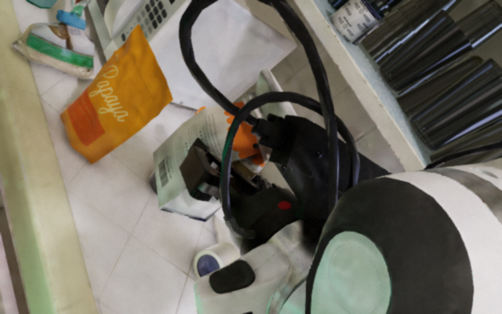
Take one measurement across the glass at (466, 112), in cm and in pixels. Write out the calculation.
Physical size ≈ 7.1 cm
Endpoints: (448, 88), (479, 129)
Size in the image = √((479 − 448)² + (129 − 88)²) = 51 px
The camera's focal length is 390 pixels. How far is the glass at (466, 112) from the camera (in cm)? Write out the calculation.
Depth = focal length × physical size ÷ size in the image = 390 × 7.1 ÷ 51 = 54.3 cm
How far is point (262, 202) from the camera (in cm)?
32.9
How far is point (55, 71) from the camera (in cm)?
62.4
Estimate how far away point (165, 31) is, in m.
0.626
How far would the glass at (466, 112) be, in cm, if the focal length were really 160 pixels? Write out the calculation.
Depth = focal length × physical size ÷ size in the image = 160 × 7.1 ÷ 51 = 22.3 cm
